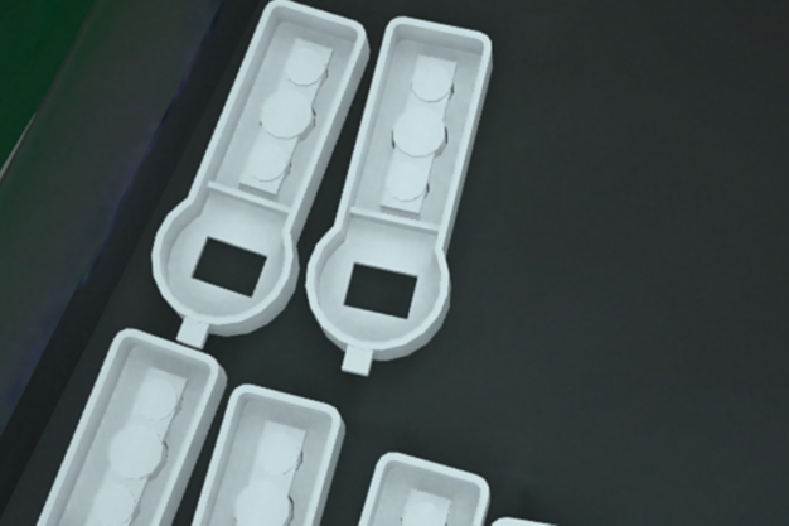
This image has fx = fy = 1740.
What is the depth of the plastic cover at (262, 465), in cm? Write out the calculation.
Physical span ~ 1.8 cm
Endpoints: (213, 451), (329, 484)
Span in pixels = sqrt((329 - 213)**2 + (484 - 451)**2) = 121 px
Depth = focal length * physical span / span in pixels = 1740 * 1.8 / 121 = 25.9 cm
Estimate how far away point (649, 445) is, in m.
0.27
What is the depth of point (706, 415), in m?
0.27
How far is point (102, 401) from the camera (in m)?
0.27
